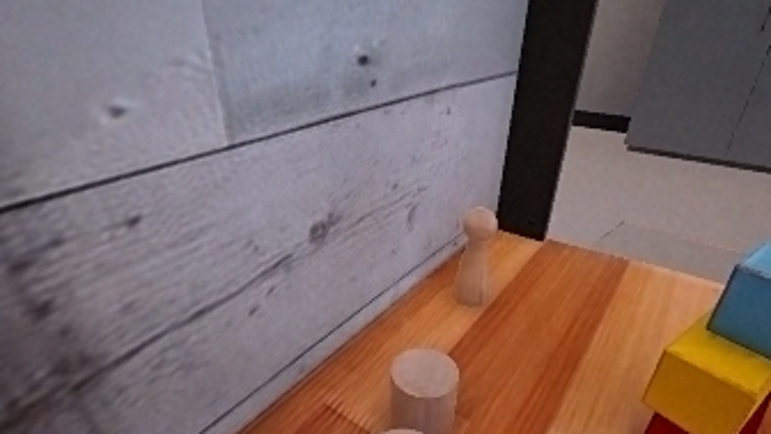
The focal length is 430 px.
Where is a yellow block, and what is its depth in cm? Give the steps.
Location: (717, 409)
Endpoints: (676, 424), (736, 344)
Size in pixels = √((736 - 676)² + (424 - 344)²) = 100 px
Real size ≈ 3.5 cm
Distance from the camera = focal length · real size / size in pixels = 430 · 3.5 / 100 = 15.1 cm
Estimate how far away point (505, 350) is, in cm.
23.6
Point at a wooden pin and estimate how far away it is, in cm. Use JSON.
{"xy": [480, 221], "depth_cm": 24.4}
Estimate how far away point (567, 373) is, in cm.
22.2
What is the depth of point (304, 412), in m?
0.200
